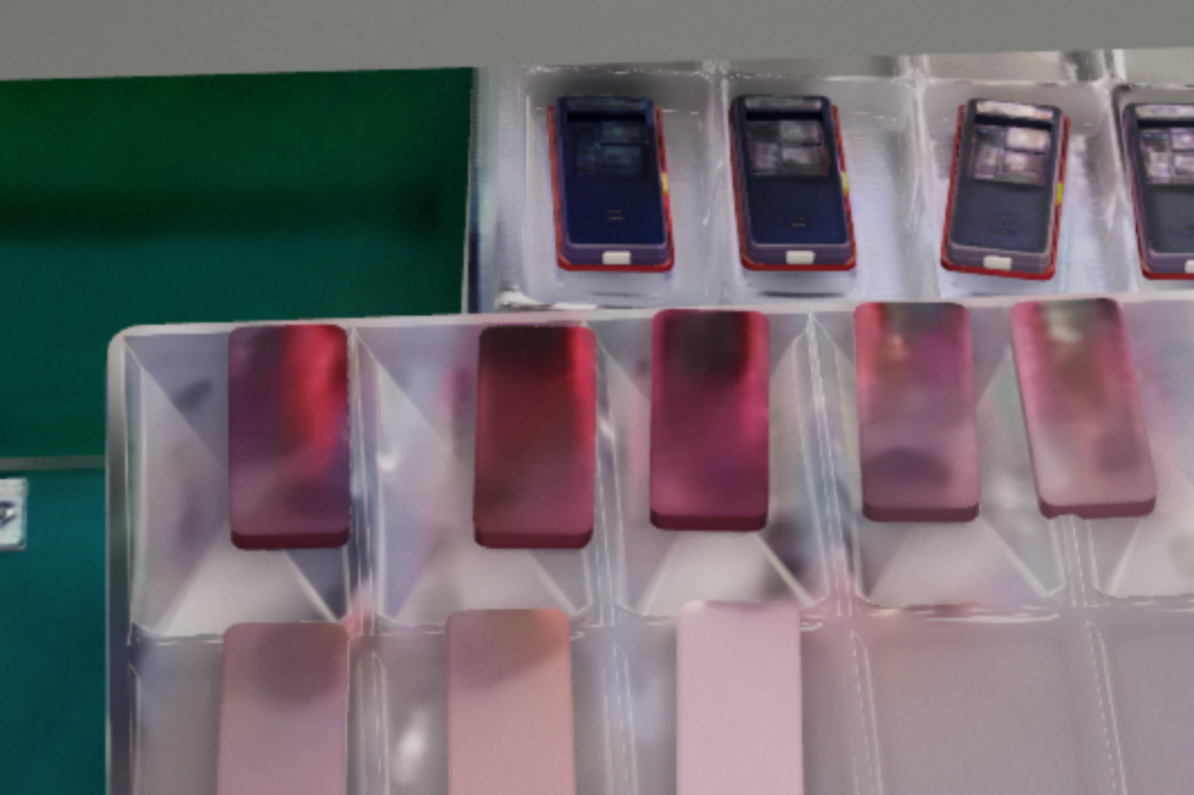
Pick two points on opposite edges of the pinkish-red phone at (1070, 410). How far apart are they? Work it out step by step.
True size ≈ 5.0 cm
Edge pixels: (1023, 419), (1139, 399)
Apparent size = √((1139 − 1023)² + (419 − 399)²) = 118 px
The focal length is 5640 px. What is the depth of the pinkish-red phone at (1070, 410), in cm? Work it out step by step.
Depth = focal length × true size / apparent size = 5640 × 5.0 / 118 = 239.0 cm
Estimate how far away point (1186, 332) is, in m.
2.39
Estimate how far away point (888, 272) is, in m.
2.53
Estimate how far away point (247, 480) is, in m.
2.28
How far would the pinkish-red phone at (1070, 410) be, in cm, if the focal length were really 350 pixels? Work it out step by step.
Depth = focal length × true size / apparent size = 350 × 5.0 / 118 = 14.8 cm
